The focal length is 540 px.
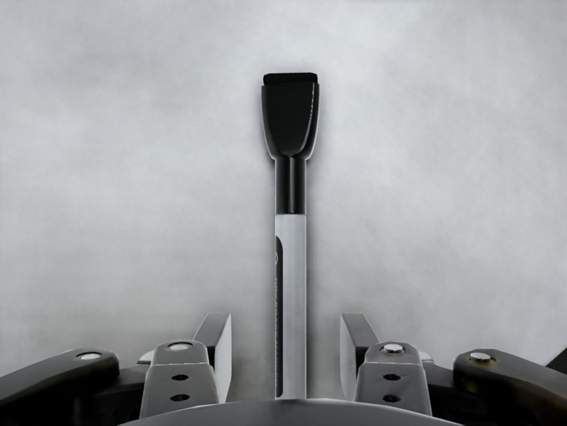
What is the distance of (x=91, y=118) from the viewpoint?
0.19 meters

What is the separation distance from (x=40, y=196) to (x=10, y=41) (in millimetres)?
56

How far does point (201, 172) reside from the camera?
18.5 cm

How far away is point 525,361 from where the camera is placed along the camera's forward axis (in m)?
0.11

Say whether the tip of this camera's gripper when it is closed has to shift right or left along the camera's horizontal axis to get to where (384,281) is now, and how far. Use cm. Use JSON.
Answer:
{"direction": "right", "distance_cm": 3.4}

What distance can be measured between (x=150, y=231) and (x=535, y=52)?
14.7 cm

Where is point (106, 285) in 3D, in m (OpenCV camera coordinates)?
(-0.059, 0.024, 0.181)

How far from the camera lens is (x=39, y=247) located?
0.18m

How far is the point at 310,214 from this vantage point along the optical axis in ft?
0.60

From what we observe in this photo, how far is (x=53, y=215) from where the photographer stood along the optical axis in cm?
18.3

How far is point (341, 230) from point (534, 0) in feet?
0.35

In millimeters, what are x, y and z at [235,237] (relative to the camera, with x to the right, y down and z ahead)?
(-16, 8, 183)

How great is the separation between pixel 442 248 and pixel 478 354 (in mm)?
70

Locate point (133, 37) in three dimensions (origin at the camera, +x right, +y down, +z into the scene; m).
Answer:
(-0.053, -0.061, 0.189)

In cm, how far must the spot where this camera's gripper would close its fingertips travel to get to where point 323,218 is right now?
4.4

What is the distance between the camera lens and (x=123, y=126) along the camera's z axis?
0.611 ft

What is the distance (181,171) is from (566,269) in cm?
13.4

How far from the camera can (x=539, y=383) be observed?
101 millimetres

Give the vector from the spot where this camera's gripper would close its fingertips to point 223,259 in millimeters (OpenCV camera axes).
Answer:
(-21, -25, 14)

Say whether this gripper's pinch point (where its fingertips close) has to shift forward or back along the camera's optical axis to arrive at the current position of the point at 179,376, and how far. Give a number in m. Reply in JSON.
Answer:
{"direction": "back", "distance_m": 0.074}

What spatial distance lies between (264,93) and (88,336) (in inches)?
3.90

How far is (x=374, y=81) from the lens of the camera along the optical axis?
18.8 cm
